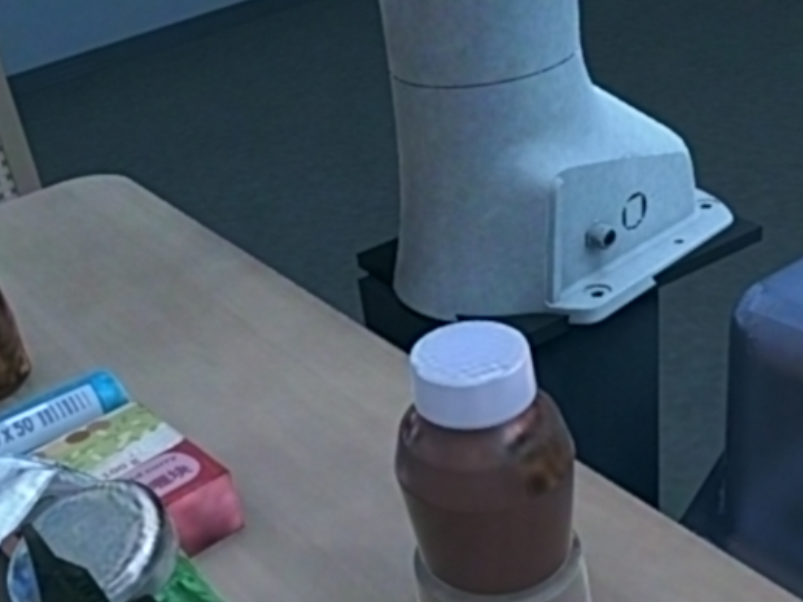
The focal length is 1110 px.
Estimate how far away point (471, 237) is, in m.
0.651
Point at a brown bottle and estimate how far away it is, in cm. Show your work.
Location: (529, 573)
Edges: (413, 563), (580, 542)
Span in pixels = √((580 − 413)² + (563 − 542)²) = 168 px
Real span ≈ 6.3 cm
Depth = focal length × real span / span in pixels = 1110 × 6.3 / 168 = 41.6 cm
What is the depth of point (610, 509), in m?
0.515
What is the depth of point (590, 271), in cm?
67.2
